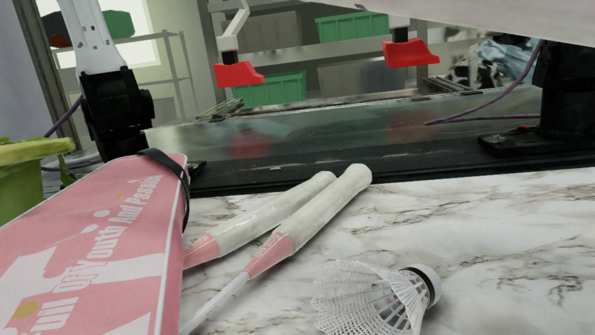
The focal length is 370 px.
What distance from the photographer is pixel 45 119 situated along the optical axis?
2.637 ft

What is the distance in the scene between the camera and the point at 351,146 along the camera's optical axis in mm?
601

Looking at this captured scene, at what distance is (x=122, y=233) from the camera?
0.264 metres

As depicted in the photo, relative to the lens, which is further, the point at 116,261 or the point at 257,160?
the point at 257,160

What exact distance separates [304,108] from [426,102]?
346 mm

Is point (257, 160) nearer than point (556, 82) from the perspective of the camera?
No

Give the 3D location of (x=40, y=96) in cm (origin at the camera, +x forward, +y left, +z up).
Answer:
(79.7, 56.0, 15.4)

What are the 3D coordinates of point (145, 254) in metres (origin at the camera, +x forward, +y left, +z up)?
(0.241, 0.100, -0.057)

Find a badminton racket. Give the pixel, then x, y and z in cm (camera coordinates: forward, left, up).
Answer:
[352, 178], at (39.1, -5.9, -1.1)

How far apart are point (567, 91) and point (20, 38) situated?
971 mm

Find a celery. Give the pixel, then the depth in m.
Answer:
(33, 149), 0.403 m

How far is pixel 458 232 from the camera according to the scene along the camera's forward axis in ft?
1.009

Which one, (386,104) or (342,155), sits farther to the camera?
(386,104)

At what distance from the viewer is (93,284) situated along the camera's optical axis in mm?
209

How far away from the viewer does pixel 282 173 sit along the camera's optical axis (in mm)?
514

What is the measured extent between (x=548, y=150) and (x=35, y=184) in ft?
2.043

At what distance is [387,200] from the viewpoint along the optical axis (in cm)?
38.7

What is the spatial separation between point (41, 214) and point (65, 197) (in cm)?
3.4

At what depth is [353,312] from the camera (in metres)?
0.217
